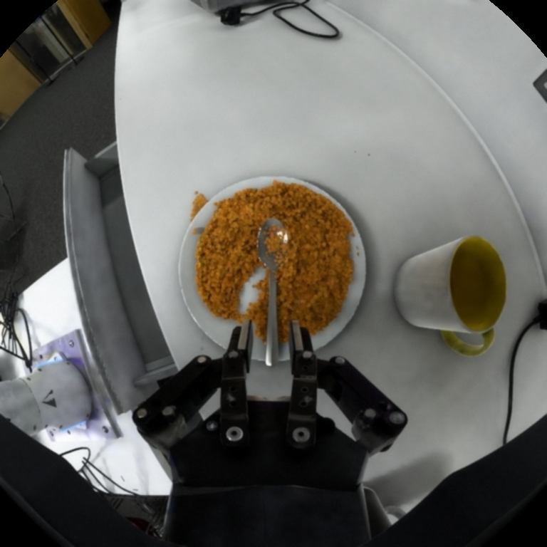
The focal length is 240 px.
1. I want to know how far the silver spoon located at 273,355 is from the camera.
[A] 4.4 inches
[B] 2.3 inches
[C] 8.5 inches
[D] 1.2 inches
[C] 8.5 inches
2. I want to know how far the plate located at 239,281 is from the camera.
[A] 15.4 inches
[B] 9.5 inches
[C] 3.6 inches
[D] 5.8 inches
[B] 9.5 inches
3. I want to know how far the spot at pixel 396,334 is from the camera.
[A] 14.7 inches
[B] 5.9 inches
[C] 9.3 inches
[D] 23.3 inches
[C] 9.3 inches
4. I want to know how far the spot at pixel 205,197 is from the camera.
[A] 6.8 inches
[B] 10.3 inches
[B] 10.3 inches
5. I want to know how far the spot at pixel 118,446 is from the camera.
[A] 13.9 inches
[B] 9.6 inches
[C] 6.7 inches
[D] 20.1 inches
[A] 13.9 inches
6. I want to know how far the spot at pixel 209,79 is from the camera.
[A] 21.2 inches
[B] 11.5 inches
[B] 11.5 inches
